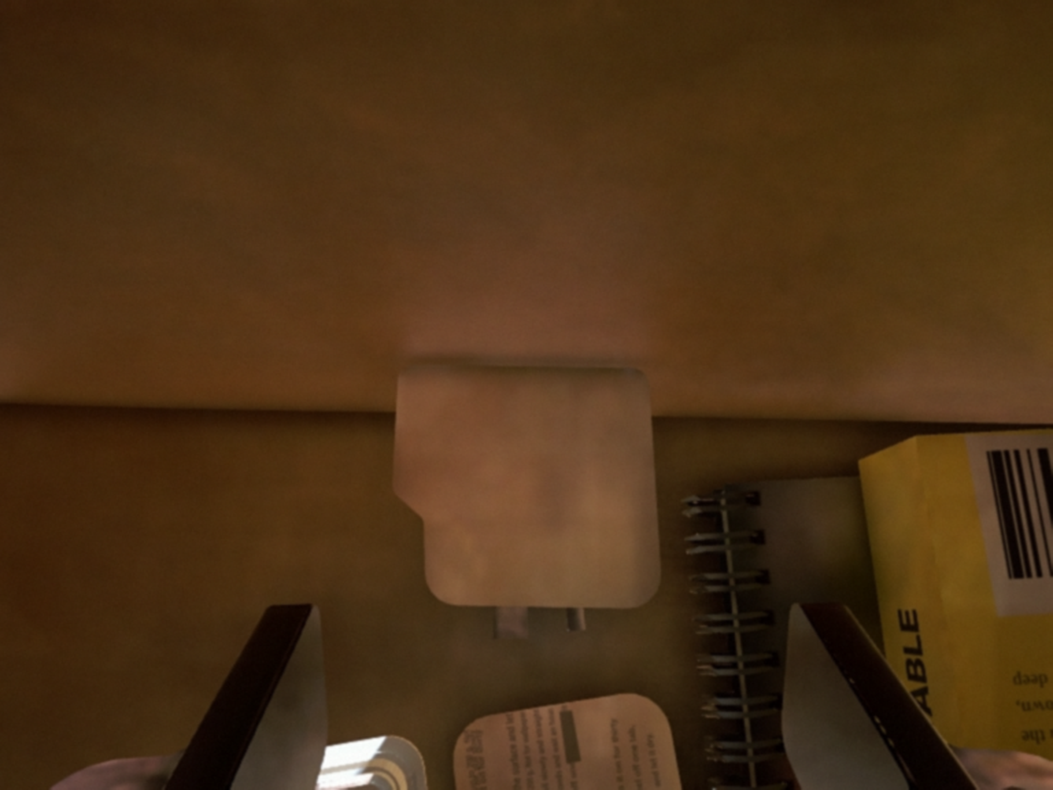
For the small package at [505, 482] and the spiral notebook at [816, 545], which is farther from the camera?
the spiral notebook
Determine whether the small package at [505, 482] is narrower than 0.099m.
yes
